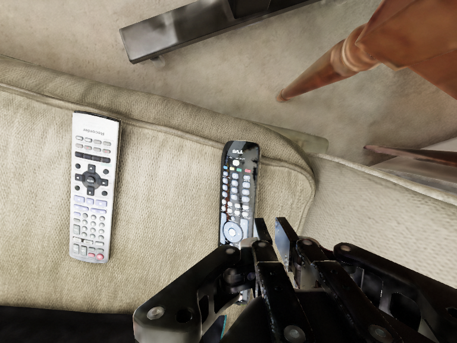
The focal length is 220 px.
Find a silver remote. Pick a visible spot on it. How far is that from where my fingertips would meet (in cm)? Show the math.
Where the fingertips would meet: pixel (268, 229), depth ≈ 16.6 cm
Silver remote: pixel (93, 216), depth ≈ 26.8 cm
Forward = object depth − fingertip depth = 26.8 − 16.6 = 10.2 cm
Right of the fingertips ≈ -19.7 cm
Down from the fingertips ≈ 1.1 cm
Straight-line distance = √(forward² + right² + down²) = √(10.2² + (-19.7)² + 1.1²) = 22.2 cm
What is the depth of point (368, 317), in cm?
6.9
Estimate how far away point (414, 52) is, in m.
0.196
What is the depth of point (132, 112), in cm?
28.6
